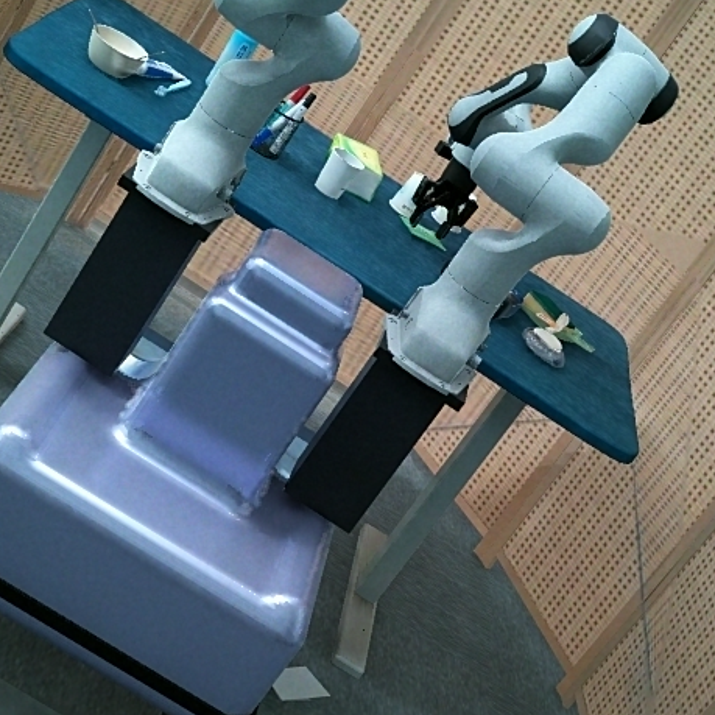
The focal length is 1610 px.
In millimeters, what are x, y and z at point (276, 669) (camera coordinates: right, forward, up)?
(-129, 2565, -497)

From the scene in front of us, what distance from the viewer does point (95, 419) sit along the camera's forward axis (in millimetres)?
2699

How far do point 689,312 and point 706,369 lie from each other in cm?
16.5

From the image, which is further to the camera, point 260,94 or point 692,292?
point 692,292

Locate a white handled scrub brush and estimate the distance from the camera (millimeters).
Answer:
(552, 355), 3100 millimeters

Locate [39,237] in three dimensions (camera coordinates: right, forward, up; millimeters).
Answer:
(-647, 3281, 244)

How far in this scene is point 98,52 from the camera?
2.995m

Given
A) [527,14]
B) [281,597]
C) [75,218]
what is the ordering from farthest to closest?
1. [75,218]
2. [527,14]
3. [281,597]

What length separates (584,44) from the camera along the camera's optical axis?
9.039 feet

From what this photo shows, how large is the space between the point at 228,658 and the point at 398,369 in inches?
21.24

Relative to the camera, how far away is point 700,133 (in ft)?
12.568

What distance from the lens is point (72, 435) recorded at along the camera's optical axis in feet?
8.578

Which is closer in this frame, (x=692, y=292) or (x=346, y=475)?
(x=346, y=475)

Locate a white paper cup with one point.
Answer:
(329, 176)

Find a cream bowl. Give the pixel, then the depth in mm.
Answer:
[120, 53], 2985 mm

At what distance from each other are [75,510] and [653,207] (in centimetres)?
190.6

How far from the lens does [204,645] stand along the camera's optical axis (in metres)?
2.550

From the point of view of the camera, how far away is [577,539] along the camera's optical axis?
12.579 feet

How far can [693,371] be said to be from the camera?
3.697 metres

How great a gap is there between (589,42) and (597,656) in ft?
5.034

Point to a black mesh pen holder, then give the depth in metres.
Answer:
(264,147), 3.201 metres
